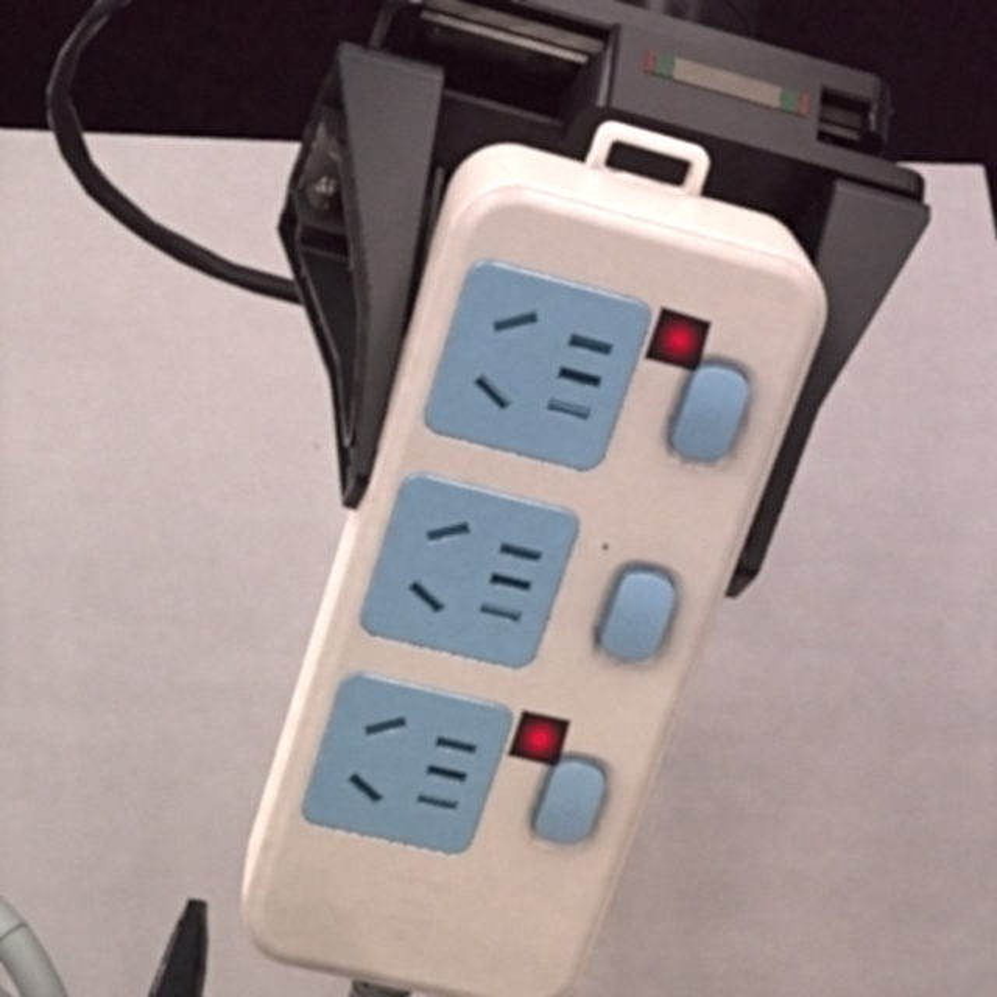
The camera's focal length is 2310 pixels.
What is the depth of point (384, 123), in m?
0.427
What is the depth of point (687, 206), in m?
0.421
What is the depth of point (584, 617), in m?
0.434
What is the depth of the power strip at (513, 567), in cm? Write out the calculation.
Actual size ≈ 7.2 cm
Edges: (347, 517), (711, 628)
Size in the image = √((711 - 347)² + (628 - 517)²) = 381 px
Depth = focal length · actual size / size in the image = 2310 · 7.2 / 381 = 43.7 cm
